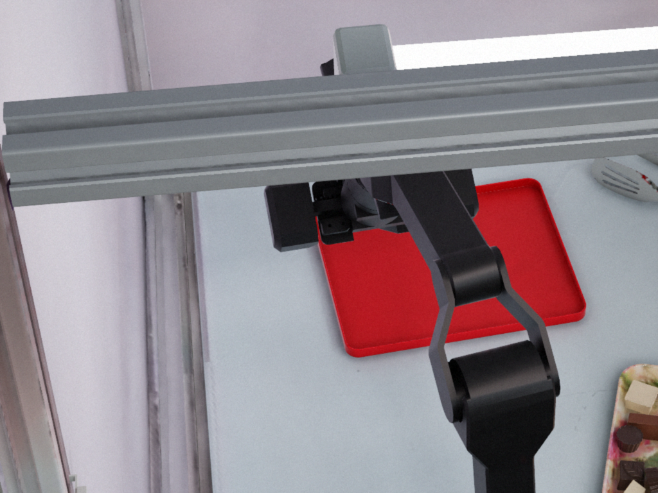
At what distance from the camera does point (11, 172) appear? [feet]
Answer: 2.5
Depth to the white chocolate near (640, 395), please. [feet]
Answer: 6.2
Let me know the depth of point (416, 304). [feet]
Answer: 6.6
Compute the depth of point (442, 299) in camera coordinates. [feet]
Answer: 4.7
Where along the depth axis is point (383, 369), counting from the camera? [feet]
Answer: 6.4
